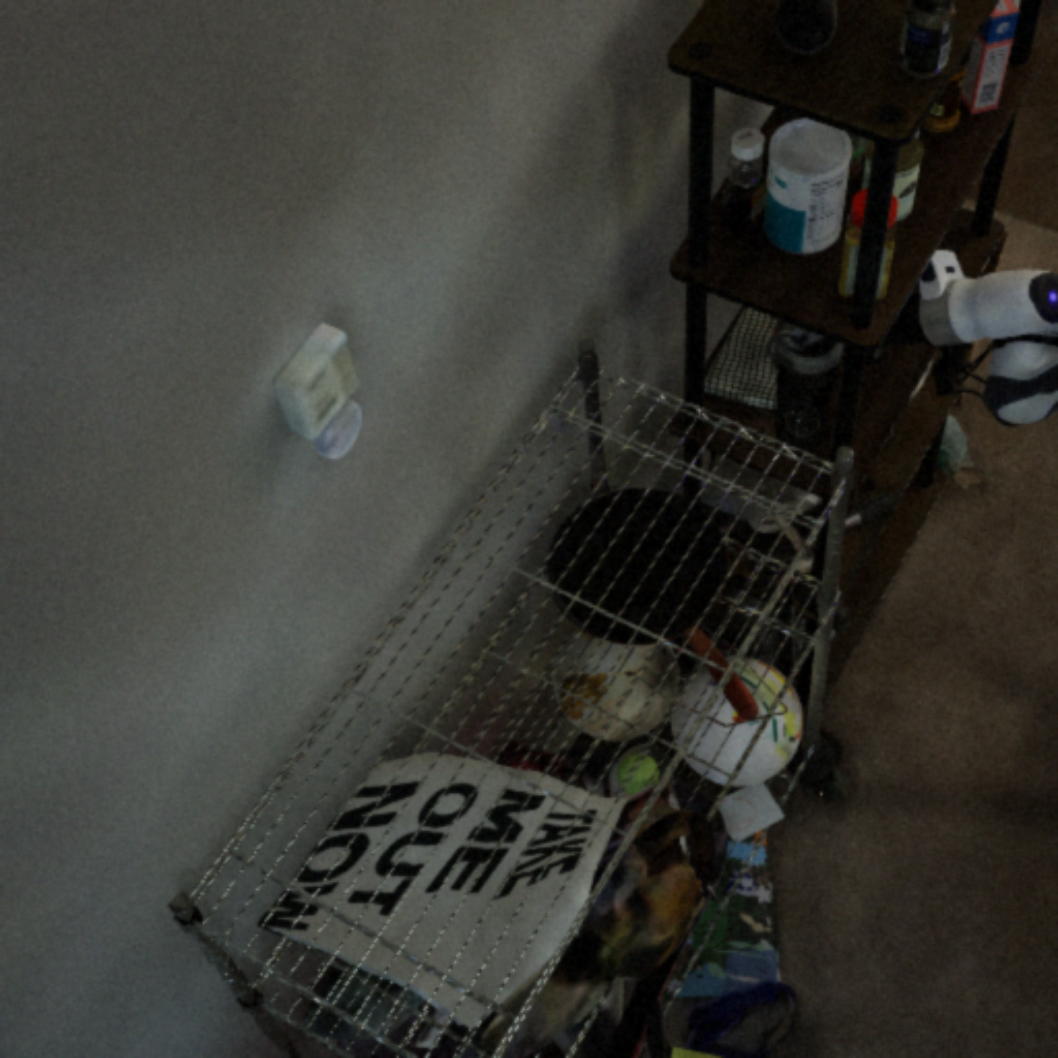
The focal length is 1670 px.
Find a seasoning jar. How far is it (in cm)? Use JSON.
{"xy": [926, 23], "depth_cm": 177.9}
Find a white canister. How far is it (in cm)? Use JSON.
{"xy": [819, 205], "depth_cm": 210.2}
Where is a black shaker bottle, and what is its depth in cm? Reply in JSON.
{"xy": [800, 420], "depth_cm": 236.9}
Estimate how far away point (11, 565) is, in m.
1.392
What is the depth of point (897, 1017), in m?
2.677
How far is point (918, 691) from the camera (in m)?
3.001
